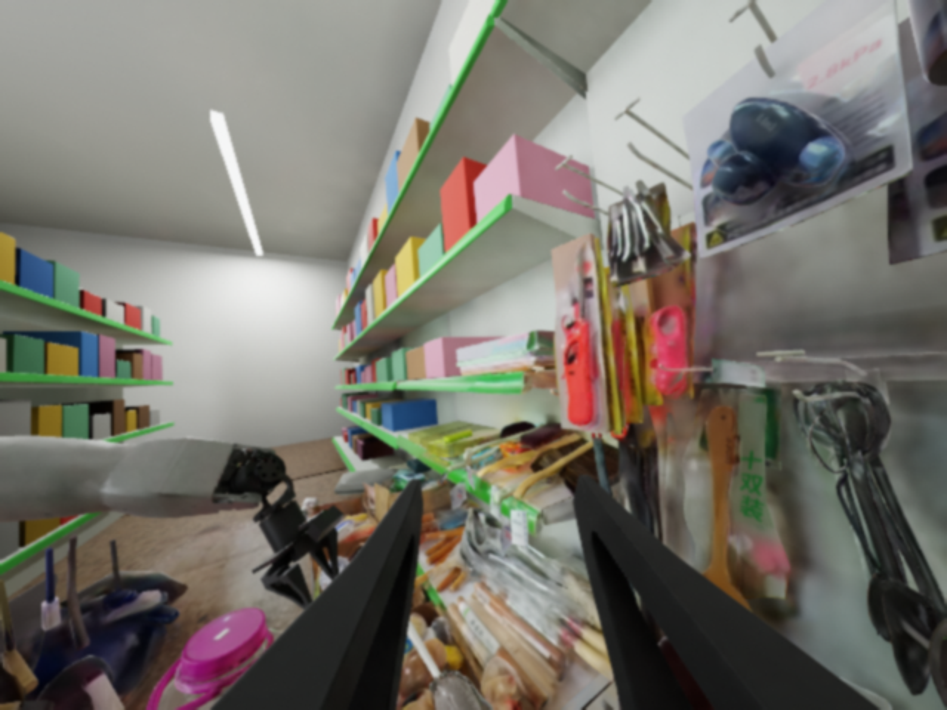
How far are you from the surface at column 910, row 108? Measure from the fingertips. The surface at column 910, row 108 lies roughly 399 millimeters from the fingertips.
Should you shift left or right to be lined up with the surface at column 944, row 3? In this image, the surface at column 944, row 3 sits on the gripper's right.
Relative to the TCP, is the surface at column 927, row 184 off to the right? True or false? True.
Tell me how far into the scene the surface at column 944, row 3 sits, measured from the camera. The scene depth at the surface at column 944, row 3 is 151 millimeters.
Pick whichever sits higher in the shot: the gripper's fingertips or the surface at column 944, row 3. In the shot, the surface at column 944, row 3 appears higher than the gripper's fingertips.
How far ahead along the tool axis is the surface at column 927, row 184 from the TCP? Along the gripper's pointing direction, the surface at column 927, row 184 lies ahead of the fingertips by 170 millimeters.
